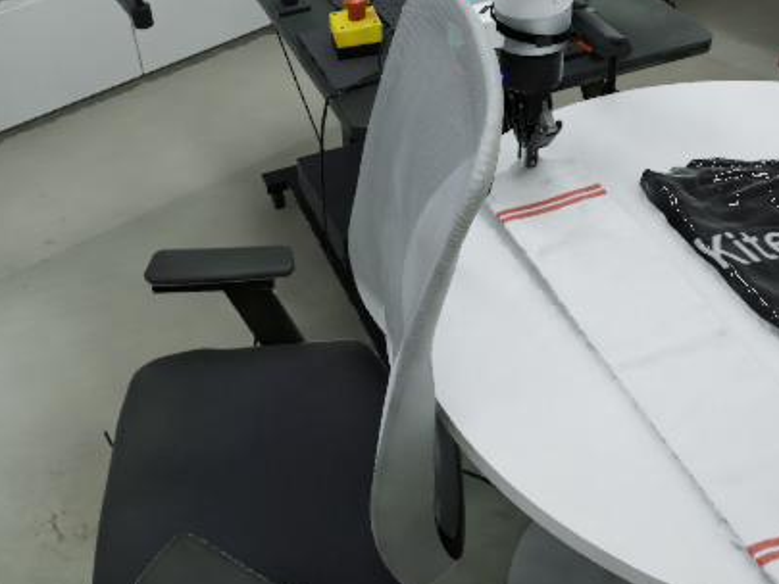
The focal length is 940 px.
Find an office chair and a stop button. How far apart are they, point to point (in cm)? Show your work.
Office chair: pixel (239, 488), depth: about 127.6 cm
Stop button: pixel (362, 33), depth: about 148.7 cm
Difference in the image plane: about 70.1 cm
Depth difference = 148.7 - 127.6 = 21.1 cm
Distance = sqrt(difference in the image plane^2 + depth difference^2) = sqrt(70.1^2 + 21.1^2) = 73.2 cm
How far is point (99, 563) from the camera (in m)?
1.24
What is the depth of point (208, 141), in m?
2.85
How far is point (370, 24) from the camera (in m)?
1.49
